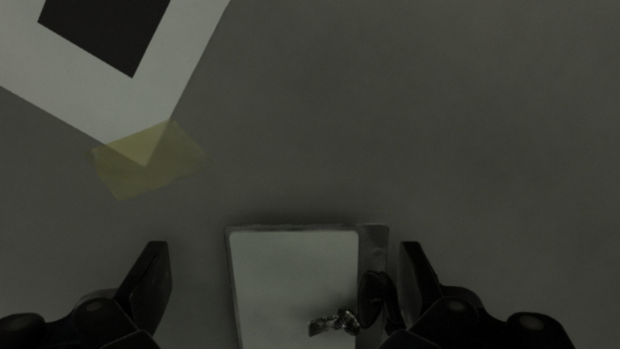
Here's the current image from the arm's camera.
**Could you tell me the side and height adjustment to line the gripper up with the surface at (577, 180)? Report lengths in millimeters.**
122 mm to the right and 22 mm up

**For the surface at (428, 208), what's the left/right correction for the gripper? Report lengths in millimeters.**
60 mm to the right

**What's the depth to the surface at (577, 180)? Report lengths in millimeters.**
approx. 196 mm

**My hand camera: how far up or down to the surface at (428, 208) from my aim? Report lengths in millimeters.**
8 mm up

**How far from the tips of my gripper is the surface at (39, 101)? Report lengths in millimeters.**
approx. 117 mm

